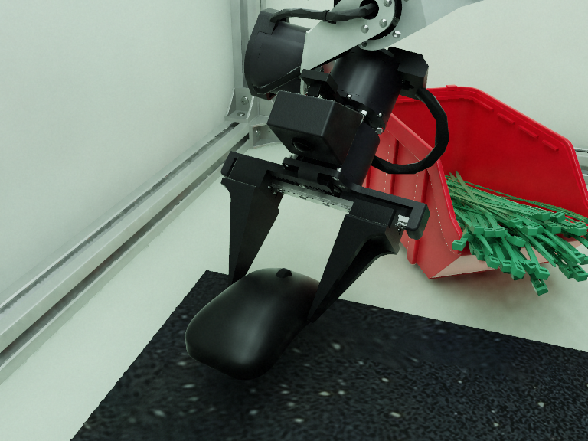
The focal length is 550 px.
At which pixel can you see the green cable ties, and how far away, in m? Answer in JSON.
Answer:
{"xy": [474, 229], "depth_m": 0.433}

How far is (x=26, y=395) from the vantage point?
1.357 feet

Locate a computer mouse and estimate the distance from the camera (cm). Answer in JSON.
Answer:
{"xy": [270, 295], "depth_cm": 36.8}

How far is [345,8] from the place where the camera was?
0.378m

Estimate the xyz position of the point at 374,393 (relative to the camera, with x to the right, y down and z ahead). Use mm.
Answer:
(59, 127, 401)

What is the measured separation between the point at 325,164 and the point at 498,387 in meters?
0.215

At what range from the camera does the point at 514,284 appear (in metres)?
0.540

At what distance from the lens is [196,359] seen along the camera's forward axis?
0.352 metres

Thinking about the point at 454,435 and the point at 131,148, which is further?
the point at 131,148

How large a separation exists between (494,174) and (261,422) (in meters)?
0.412

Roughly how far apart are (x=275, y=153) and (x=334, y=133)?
1.510ft

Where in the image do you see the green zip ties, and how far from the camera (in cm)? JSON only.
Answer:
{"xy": [504, 266], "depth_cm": 40.1}

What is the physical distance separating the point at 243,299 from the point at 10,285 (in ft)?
0.765

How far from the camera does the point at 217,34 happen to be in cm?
75.0

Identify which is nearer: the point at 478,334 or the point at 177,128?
the point at 478,334

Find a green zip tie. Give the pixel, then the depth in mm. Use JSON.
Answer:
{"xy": [543, 215], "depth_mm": 439}

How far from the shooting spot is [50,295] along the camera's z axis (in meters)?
0.457

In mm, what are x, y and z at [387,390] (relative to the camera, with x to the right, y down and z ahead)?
(69, 125, 404)

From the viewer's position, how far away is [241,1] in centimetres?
77.4

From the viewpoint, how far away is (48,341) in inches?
18.30

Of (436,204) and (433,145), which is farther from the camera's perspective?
(433,145)
